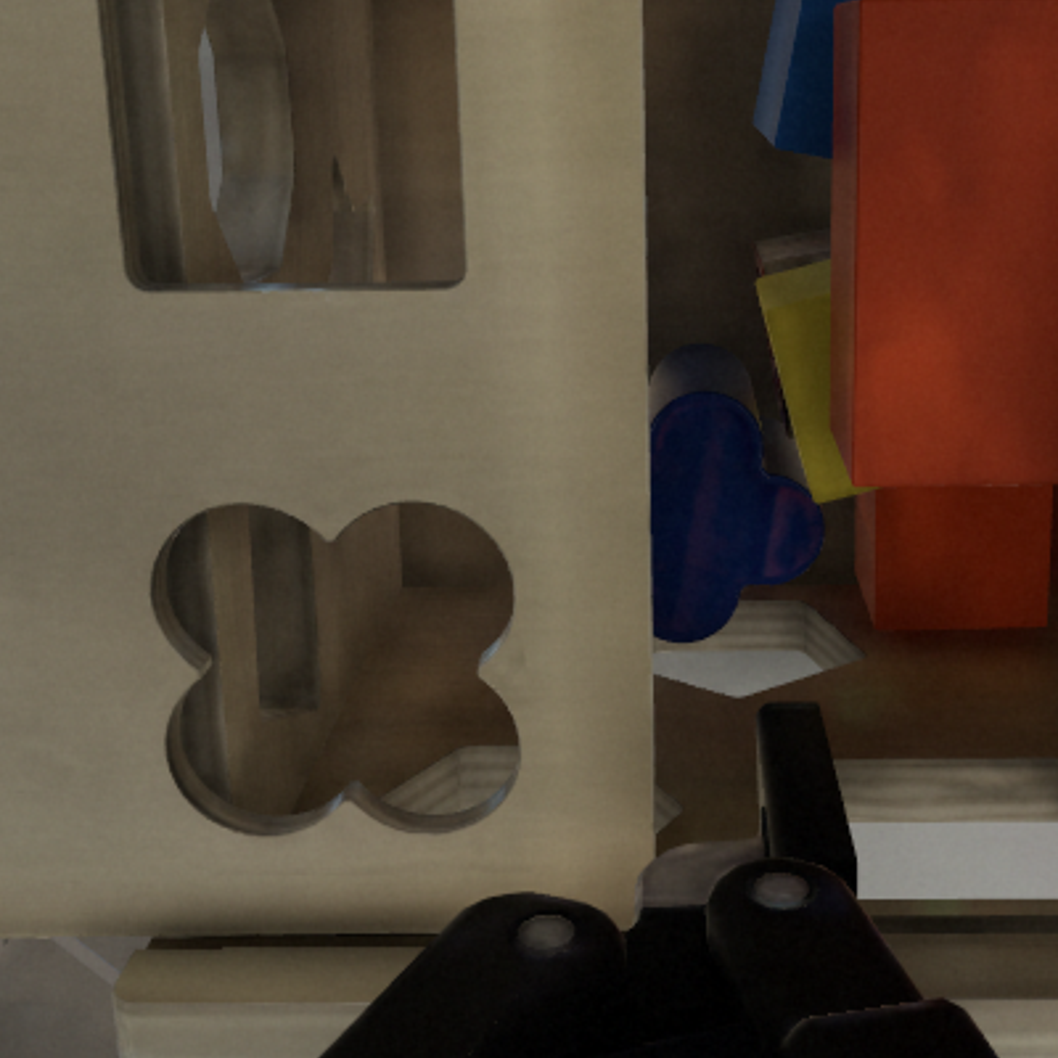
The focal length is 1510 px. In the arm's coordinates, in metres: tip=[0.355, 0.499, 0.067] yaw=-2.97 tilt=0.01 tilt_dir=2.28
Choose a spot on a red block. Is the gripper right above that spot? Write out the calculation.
Red block: pixel (916, 212)
Spot straight below the gripper: (881, 524)
Error right in the image ≈ -0.005 m (measured in the arm's xy plane; from this camera angle, the point appears right of the landing spot)
Error up in the image ≈ 0.059 m
Image right, in the arm's axes = (cos(yaw), sin(yaw)) = (cos(-2.97), sin(-2.97)) = (-0.985, -0.171)
Image up, in the arm's axes = (-sin(yaw), cos(yaw)) = (0.171, -0.985)
Move = error right * image right + error up * image up = -0.005 * (-0.985, -0.171) + 0.059 * (0.171, -0.985) = (0.015, -0.057) m
Goal = tip + move = (0.355, 0.499) + (0.015, -0.057) = (0.370, 0.442) m
Length of the move = sqrt(0.015^2 + (-0.057)^2) = 0.059 m
Lined up (within 0.02 m)? 0.059 >= 0.02, so no
